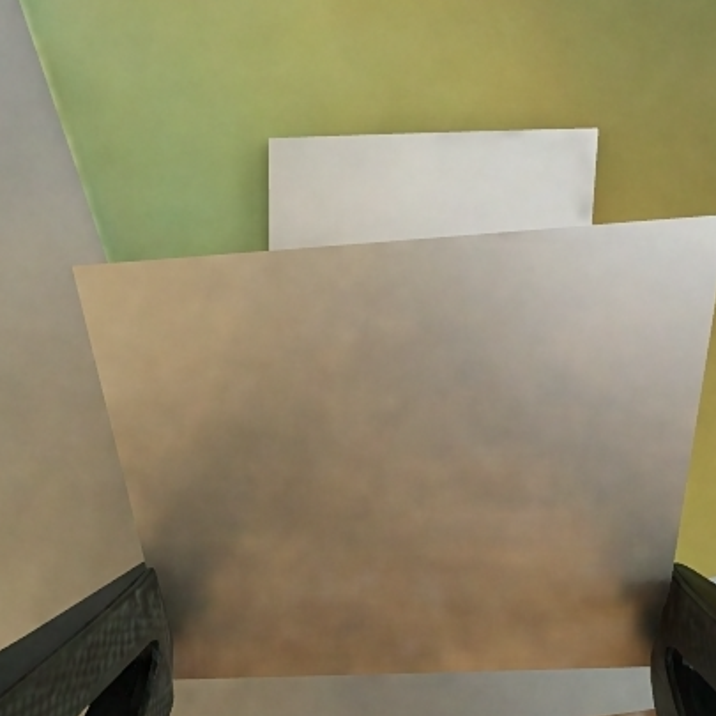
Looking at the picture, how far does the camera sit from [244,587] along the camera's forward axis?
9.4cm

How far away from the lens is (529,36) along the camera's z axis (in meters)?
0.146

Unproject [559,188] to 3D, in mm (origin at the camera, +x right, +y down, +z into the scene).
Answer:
(49, -41, 145)

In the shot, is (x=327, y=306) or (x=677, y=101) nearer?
(x=327, y=306)

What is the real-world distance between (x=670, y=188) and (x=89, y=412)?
6.30 inches

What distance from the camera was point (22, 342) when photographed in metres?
0.166

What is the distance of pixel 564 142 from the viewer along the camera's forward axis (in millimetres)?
144

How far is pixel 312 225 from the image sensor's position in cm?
15.2

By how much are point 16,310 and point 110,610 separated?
112mm

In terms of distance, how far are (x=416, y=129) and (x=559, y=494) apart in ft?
0.336

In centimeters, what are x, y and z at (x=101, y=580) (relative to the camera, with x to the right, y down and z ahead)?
(-7.1, 6.2, 17.3)

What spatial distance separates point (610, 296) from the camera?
0.228 ft

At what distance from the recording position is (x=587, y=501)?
82 millimetres

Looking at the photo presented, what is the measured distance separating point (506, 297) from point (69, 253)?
130 millimetres

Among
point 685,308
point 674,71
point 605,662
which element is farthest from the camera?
point 674,71

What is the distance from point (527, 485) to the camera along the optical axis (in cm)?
8.1

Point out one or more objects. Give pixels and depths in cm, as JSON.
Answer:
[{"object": "square offcut", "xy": [358, 414], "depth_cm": 7.9}]

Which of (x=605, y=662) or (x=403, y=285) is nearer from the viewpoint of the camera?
(x=403, y=285)
